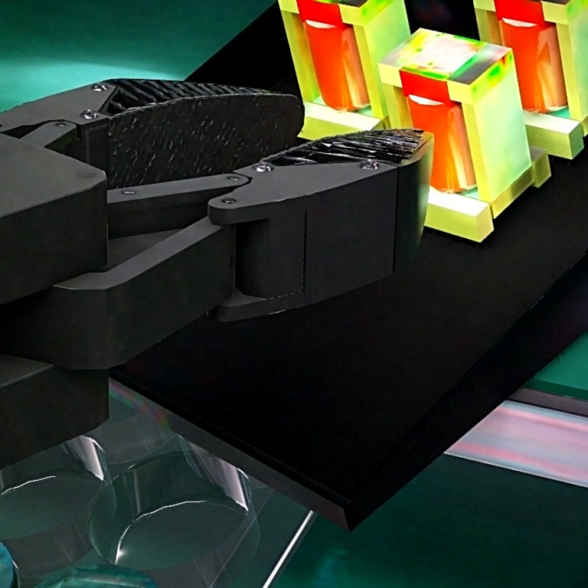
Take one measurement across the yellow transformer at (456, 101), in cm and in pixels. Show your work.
Physical size ≈ 5.5 cm
Edges: (432, 30), (495, 217)
Size in the image = √((495 - 432)² + (217 - 30)²) = 197 px
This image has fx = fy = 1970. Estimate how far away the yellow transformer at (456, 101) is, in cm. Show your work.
Depth = focal length · physical size / size in the image = 1970 · 5.5 / 197 = 55.0 cm
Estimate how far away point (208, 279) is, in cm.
42.2
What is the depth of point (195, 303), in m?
0.42
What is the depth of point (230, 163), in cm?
51.6
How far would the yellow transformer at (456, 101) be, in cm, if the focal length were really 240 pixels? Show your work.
Depth = focal length · physical size / size in the image = 240 · 5.5 / 197 = 6.7 cm
